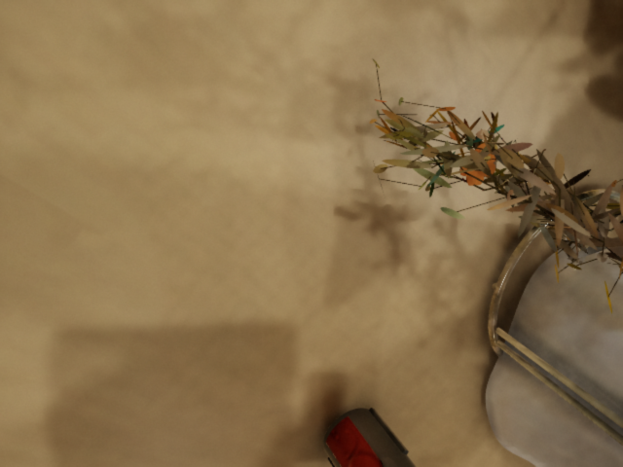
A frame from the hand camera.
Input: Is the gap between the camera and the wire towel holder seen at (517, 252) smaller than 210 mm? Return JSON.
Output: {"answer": false}
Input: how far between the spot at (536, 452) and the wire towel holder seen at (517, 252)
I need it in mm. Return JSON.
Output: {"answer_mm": 138}
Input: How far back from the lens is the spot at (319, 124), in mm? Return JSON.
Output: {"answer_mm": 208}
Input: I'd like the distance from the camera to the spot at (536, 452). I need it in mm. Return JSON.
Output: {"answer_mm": 330}
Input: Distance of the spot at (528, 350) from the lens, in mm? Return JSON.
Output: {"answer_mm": 290}
